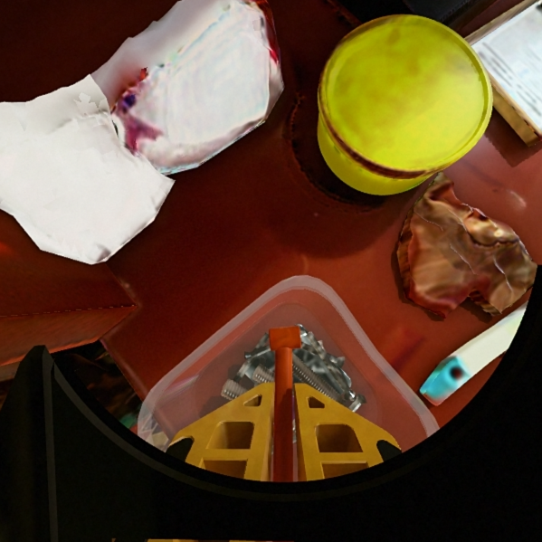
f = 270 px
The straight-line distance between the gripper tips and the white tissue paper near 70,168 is 15.5 centimeters.
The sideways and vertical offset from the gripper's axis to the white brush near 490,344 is 12.1 centimeters right and 2.6 centimeters down.
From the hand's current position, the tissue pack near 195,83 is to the left.
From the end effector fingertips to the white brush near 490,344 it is 13.2 centimeters.
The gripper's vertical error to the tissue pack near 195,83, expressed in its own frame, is 10.9 centimeters up.
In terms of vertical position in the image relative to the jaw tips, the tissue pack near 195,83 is further up.
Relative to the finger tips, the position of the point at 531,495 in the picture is lower.
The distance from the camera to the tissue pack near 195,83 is 15.6 centimeters.
